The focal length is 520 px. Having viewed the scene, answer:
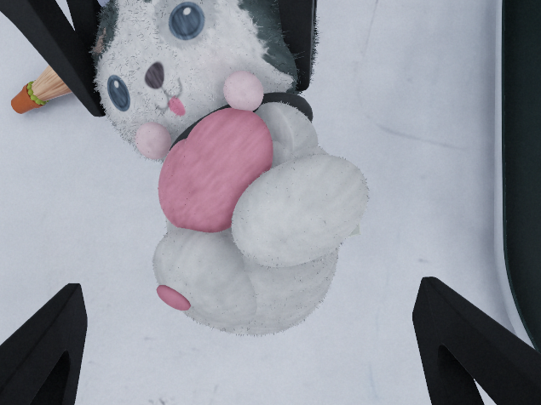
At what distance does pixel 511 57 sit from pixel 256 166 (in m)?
0.194

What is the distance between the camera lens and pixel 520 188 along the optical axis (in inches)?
9.27

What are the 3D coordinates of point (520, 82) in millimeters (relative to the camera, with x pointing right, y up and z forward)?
(113, 56, 244)

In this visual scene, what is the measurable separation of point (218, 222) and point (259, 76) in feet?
0.117

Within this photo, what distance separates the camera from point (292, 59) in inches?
4.68

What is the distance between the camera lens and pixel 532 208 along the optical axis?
0.765ft

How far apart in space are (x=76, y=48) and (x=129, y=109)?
0.067 feet

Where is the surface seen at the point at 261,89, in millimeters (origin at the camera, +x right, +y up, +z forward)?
(-2, 24, 109)

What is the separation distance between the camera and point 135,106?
126 mm

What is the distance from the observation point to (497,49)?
0.236m

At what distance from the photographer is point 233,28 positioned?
0.363ft

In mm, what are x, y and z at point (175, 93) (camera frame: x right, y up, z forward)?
(-22, 26, 117)

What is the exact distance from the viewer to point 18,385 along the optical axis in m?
0.088

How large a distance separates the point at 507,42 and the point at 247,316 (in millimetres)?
206

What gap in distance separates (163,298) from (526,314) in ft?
0.576

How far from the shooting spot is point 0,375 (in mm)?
85

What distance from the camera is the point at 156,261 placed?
10.8 cm

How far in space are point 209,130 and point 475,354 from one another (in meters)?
0.066
